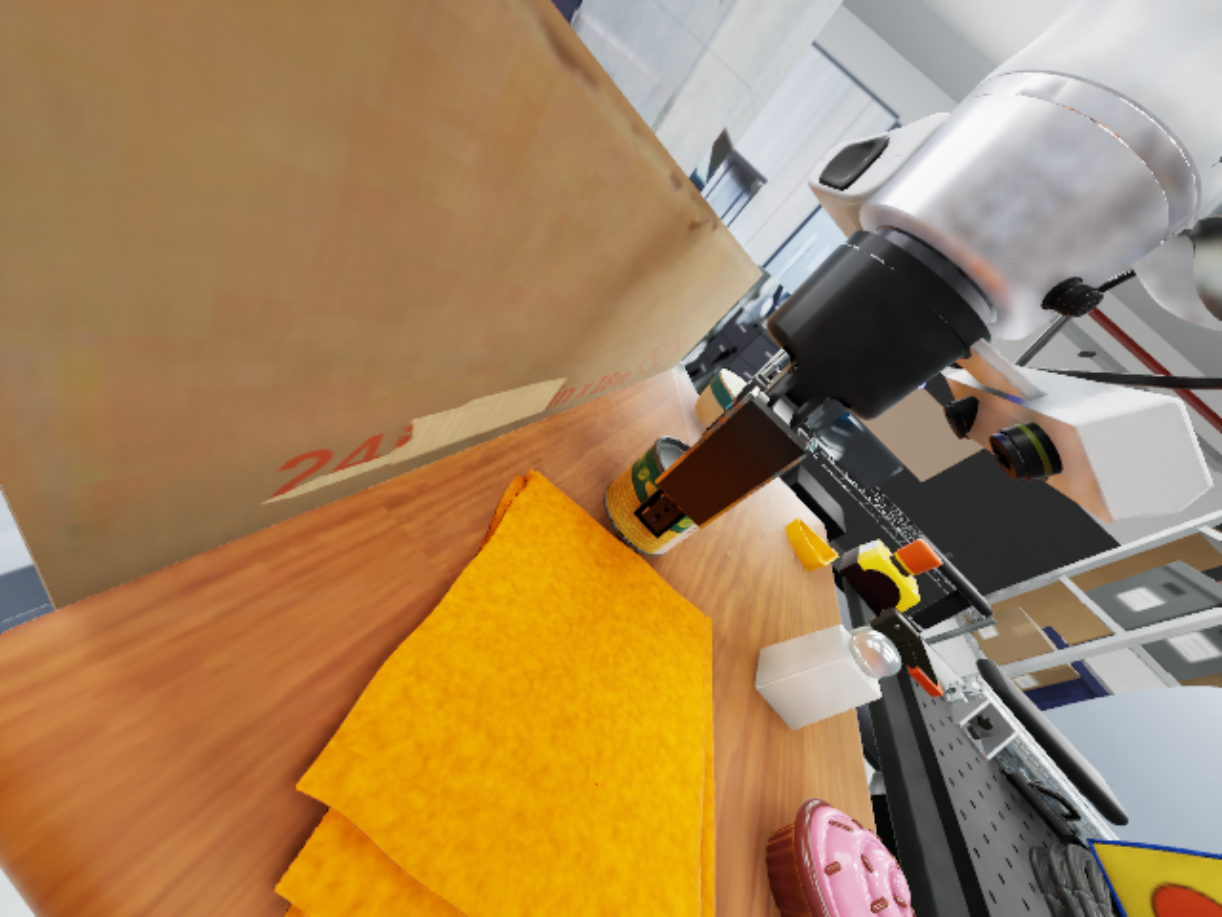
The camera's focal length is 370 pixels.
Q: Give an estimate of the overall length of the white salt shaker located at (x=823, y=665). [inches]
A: A ruler laid along the white salt shaker located at (x=823, y=665) would read about 3.3 inches.
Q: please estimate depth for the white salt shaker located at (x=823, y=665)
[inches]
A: Along the camera's viewing axis, the white salt shaker located at (x=823, y=665) is 8.4 inches out.
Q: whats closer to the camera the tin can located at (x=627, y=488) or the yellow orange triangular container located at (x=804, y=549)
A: When the tin can located at (x=627, y=488) and the yellow orange triangular container located at (x=804, y=549) are compared by distance to the camera, the closer is the tin can.
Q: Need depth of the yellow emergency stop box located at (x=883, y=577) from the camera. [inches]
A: From the lens, the yellow emergency stop box located at (x=883, y=577) is about 19.4 inches away.
